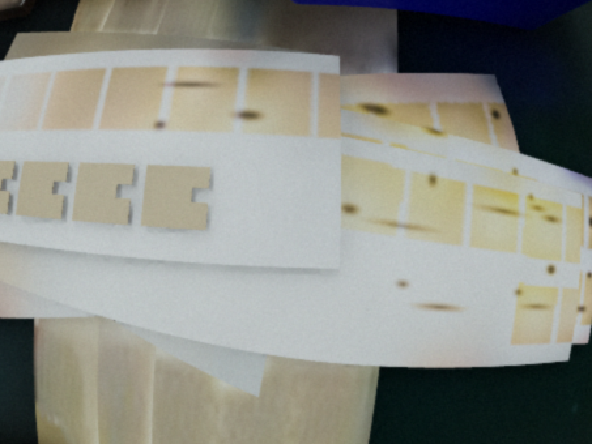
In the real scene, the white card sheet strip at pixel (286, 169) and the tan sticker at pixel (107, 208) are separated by 44mm, point to point.
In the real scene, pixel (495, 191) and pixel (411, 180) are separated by 27mm, point to point.
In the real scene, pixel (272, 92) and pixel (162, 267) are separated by 51mm, point to point.
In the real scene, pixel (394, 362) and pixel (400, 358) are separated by 2mm, point to point.
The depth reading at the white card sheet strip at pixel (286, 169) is 85mm.
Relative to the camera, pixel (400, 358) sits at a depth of 85mm.
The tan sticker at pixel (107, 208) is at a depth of 79mm.
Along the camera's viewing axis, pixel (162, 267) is 83mm out.
